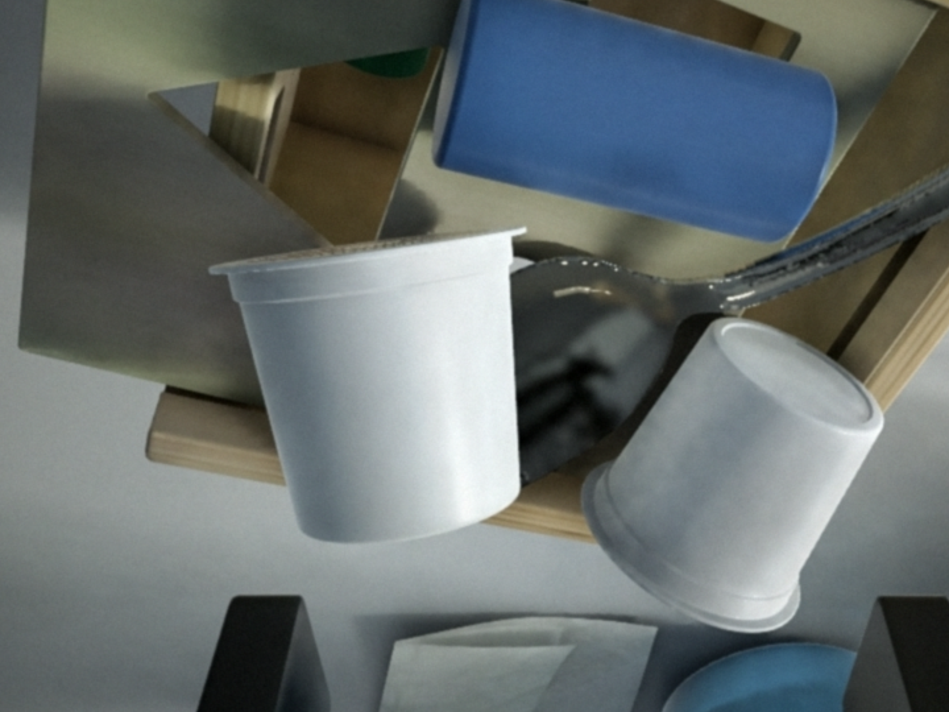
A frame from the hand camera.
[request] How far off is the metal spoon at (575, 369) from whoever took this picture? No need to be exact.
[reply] 0.21 m
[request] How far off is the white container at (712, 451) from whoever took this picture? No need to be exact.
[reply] 0.18 m
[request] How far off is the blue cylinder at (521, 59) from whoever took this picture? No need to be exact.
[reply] 0.14 m
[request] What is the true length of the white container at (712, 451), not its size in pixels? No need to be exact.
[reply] 0.06 m
